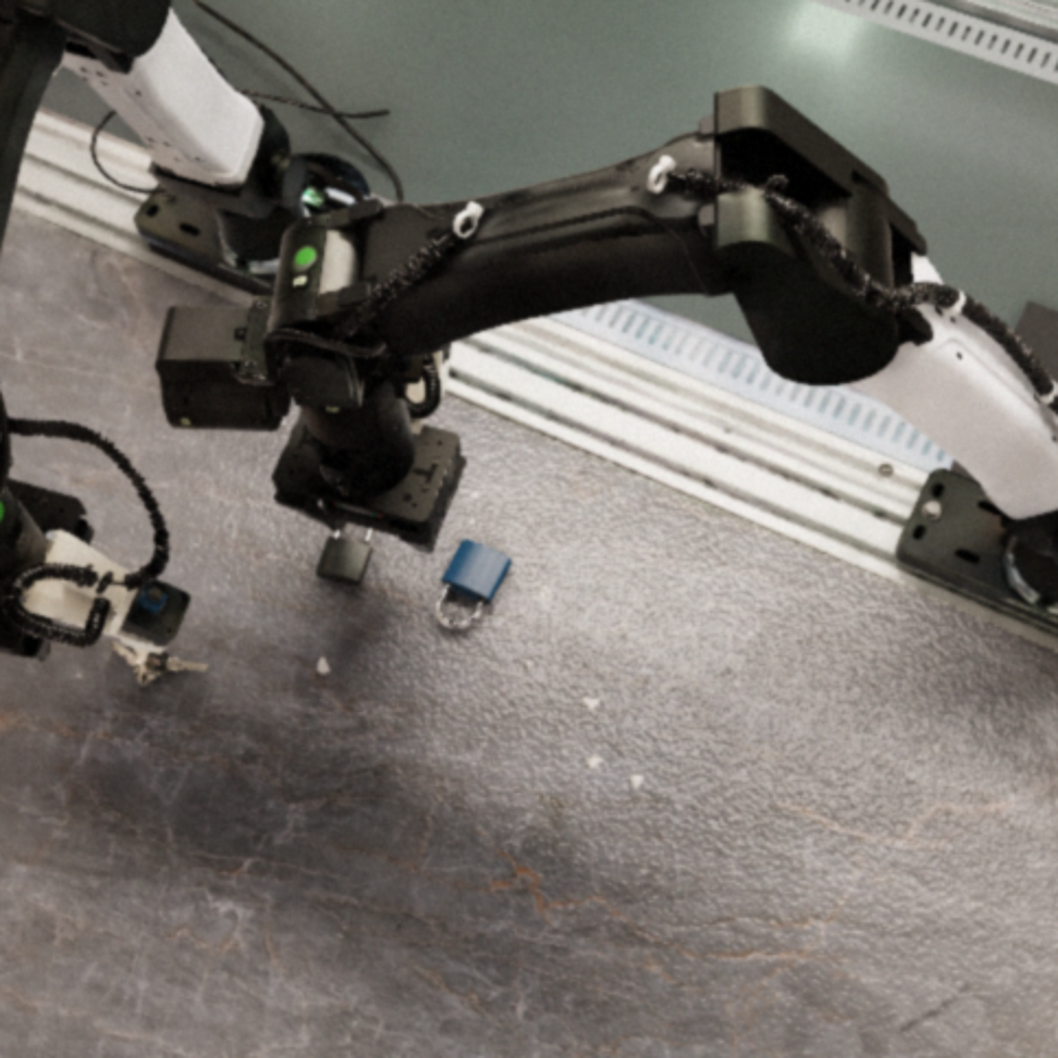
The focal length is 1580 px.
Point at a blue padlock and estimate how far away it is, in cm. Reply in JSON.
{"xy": [472, 572], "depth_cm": 106.0}
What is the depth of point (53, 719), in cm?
104.5
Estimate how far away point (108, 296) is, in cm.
119.6
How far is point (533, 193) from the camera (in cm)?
75.6
